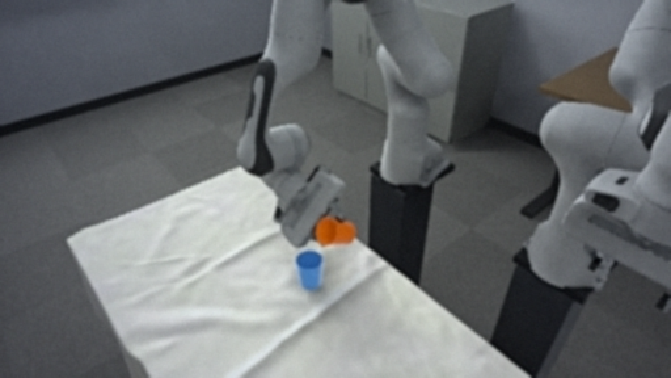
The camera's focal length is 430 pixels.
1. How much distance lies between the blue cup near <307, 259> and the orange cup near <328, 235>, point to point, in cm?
approximately 7.7 centimetres
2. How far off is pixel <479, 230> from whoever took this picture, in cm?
approximately 225.2 centimetres
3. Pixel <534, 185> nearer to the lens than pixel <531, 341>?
no
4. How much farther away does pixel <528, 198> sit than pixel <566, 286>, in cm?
approximately 150.0 centimetres
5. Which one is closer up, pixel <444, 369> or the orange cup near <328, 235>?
pixel <444, 369>
